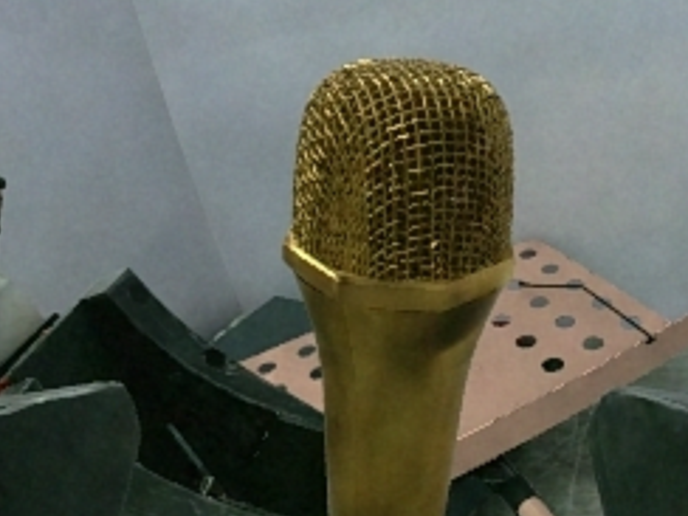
Question: For the spot at [1, 153] and the gold microphone at [376, 207], how much farther from the camera is the first? No need to be exact.
Answer: 61 cm.

Question: Which is farther away in this picture, the spot at [607, 153] or the spot at [492, 108]?
Answer: The spot at [607, 153].

Question: How far apart, point to point, are the spot at [534, 246] and the gold microphone at [376, 207]? No need to be exact.
Answer: 63 cm.

Question: Guess how far the spot at [534, 246] is from the lens. No need to be exact.
Answer: 71 cm.

Question: Work out how far the spot at [492, 108] is from the spot at [7, 173]. No need to be exact.
Answer: 75 cm.

Question: Next, the distance between the spot at [1, 153] and the spot at [607, 153]. No need to be exact.
Answer: 68 cm.

